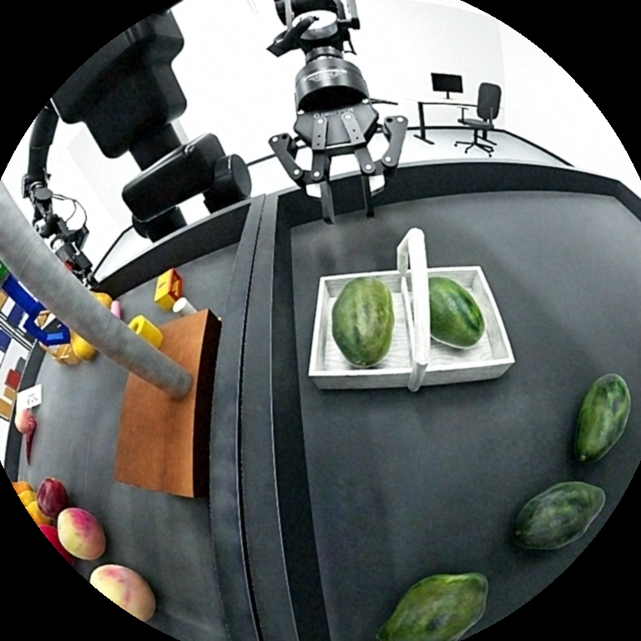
Prompt: distance from camera to the yellow box at (165, 285) (millimeters)?
Response: roughly 366 millimetres

Prompt: Looking at this photo, is the spot at pixel (70, 409) farther from the camera than the green fruit at (372, 343)?
Response: yes

Prompt: depth from camera for the spot at pixel (179, 87)
[millimeters]
Response: roughly 289 millimetres

Prompt: The spot at pixel (275, 211) or the spot at pixel (275, 554): which one is nearer the camera?
Response: the spot at pixel (275, 554)

Prompt: How far off is the spot at pixel (401, 205) from whoever took this picture (millimeters)?
Response: roughly 385 millimetres

